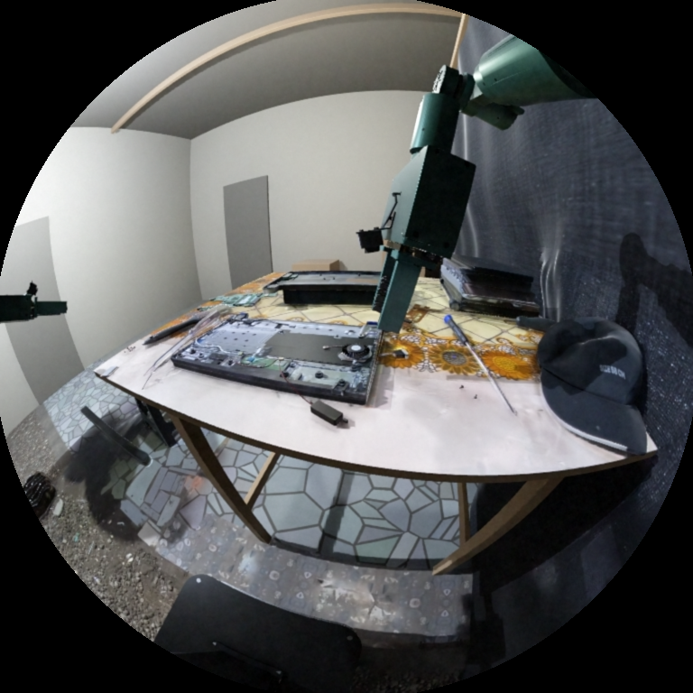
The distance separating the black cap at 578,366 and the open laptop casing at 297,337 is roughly 38.0 cm.
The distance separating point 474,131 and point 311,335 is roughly 142.4 cm.
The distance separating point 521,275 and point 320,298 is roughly 42.2 cm.
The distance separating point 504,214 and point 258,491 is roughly 144.3 cm.
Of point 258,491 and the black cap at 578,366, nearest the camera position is the black cap at 578,366.
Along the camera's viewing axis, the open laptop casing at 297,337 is 33.2 cm out.
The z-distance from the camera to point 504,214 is 76.7 cm.
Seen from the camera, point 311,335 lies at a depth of 33.6 cm.
